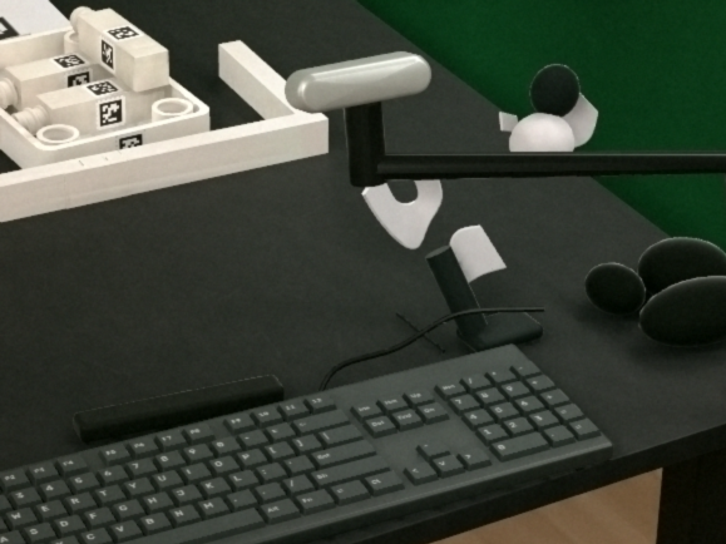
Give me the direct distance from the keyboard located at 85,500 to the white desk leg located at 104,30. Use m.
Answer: 0.61 m
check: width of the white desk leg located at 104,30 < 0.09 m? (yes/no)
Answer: yes
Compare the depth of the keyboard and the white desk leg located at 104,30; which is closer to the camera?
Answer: the keyboard
